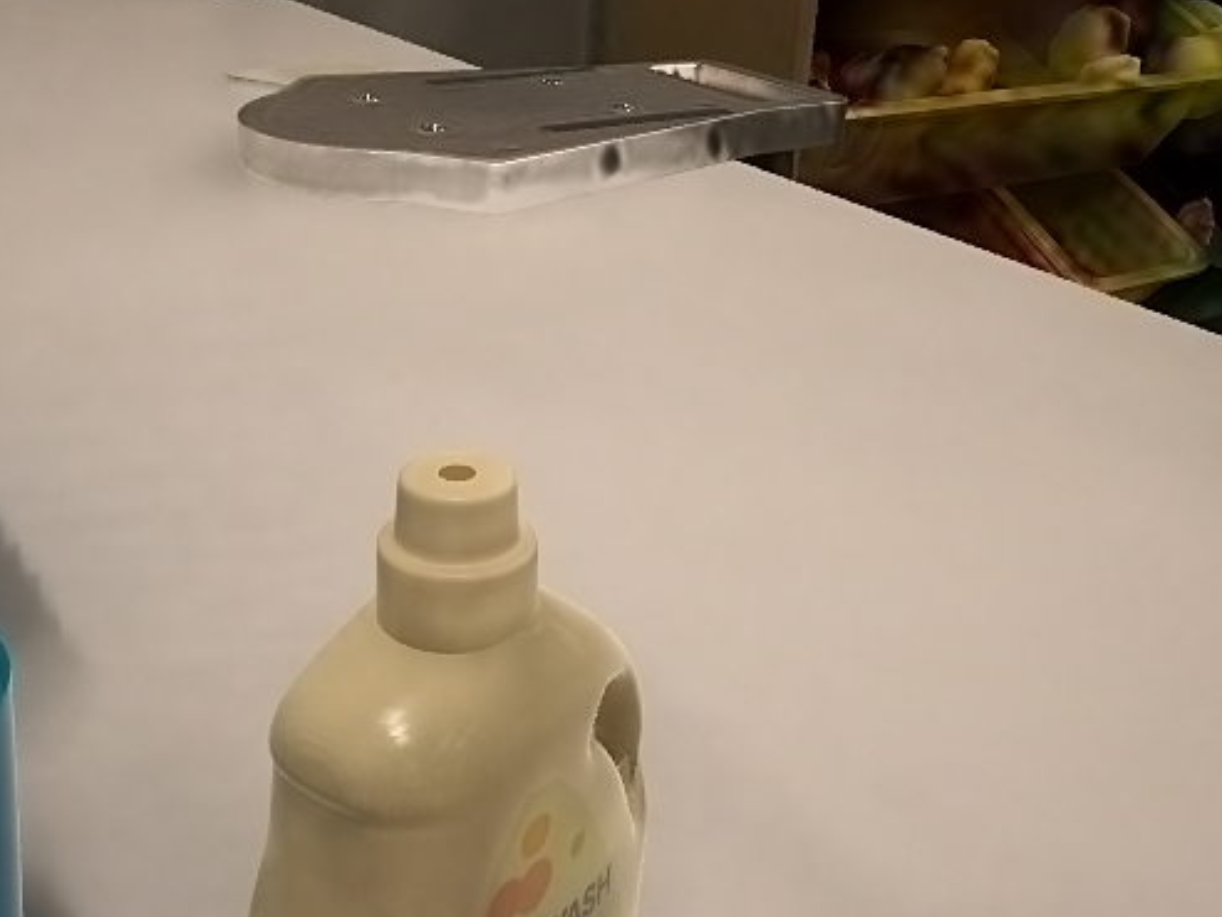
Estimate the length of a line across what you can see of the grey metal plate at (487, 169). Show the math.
Actual span ≈ 28.2 cm
Edge pixels: (240, 151), (844, 126)
Span in the image = sqrt((844 - 240)^2 + (151 - 126)^2) = 605 px
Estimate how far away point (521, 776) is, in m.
0.142
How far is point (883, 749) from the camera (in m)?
0.255
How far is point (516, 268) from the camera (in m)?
0.499
